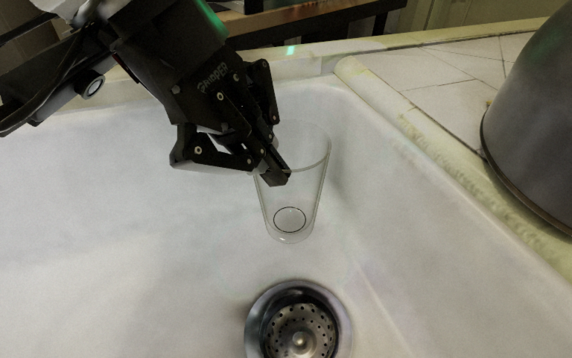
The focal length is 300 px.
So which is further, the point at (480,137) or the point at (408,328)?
the point at (408,328)

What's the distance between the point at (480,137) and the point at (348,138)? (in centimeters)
16.0 cm

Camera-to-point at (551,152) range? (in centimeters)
17.7 cm

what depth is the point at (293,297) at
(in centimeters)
35.0 cm

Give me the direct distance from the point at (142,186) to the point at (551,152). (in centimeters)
39.1 cm

